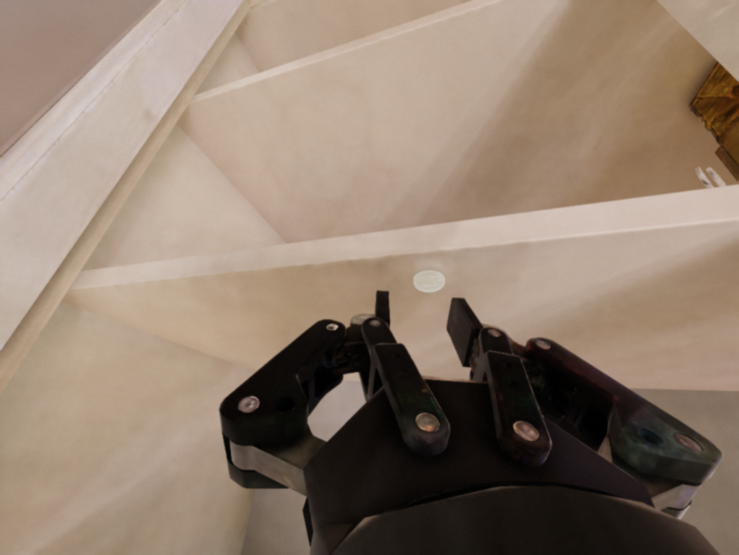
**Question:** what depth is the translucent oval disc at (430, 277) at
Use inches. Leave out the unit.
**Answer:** 6.9

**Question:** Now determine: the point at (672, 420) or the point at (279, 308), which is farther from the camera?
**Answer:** point at (279, 308)

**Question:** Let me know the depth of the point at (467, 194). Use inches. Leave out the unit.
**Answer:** 19.4

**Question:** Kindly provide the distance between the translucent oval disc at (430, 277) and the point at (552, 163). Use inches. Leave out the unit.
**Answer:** 15.2

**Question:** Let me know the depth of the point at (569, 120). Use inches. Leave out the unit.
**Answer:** 14.6

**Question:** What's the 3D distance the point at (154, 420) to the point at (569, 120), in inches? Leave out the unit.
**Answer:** 25.5

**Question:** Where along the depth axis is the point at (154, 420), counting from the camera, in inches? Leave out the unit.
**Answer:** 14.0

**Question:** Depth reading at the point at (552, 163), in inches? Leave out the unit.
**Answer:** 16.9

